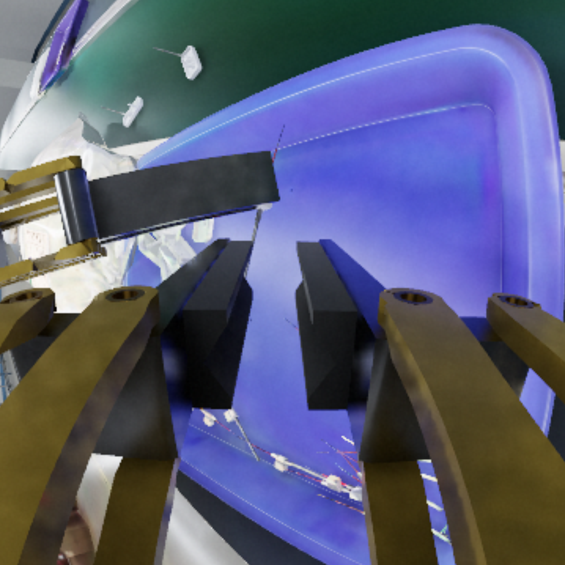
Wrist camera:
Input: How far do you reckon the purple tray near 76,22 is from the spot at 197,132 in metres?
Output: 0.942 metres
Input: Camera distance of the spot at 361,191 in metres?
Output: 0.199 metres
Input: Which of the purple tray near 76,22 or the spot at 520,177 is the shorter distance from the camera?
Output: the spot at 520,177
Input: Is the spot at 142,480 at a shallower depth than the spot at 186,188? (yes/no)
Output: yes
Input: the camera and the spot at 288,516 more than 0.09 metres apart? (yes/no)
Output: yes
